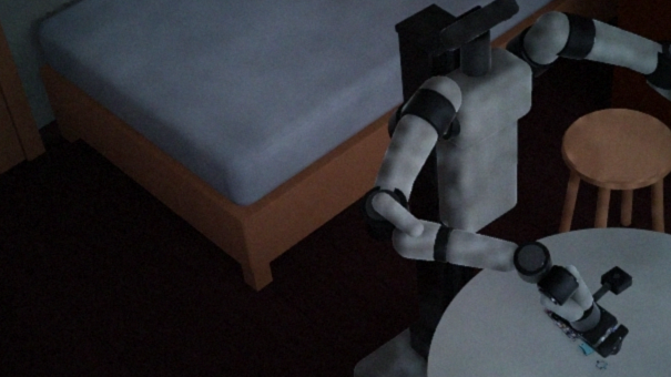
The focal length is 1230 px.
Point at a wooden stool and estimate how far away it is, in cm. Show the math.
Location: (595, 158)
Endpoints: (571, 170), (666, 174)
Size in pixels = √((666 - 571)² + (174 - 170)²) = 95 px
Actual size ≈ 25.0 cm
Distance = focal length × actual size / size in pixels = 1230 × 25.0 / 95 = 323.7 cm
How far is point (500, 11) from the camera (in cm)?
237.1
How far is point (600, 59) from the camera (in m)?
2.483
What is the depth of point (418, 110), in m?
2.278
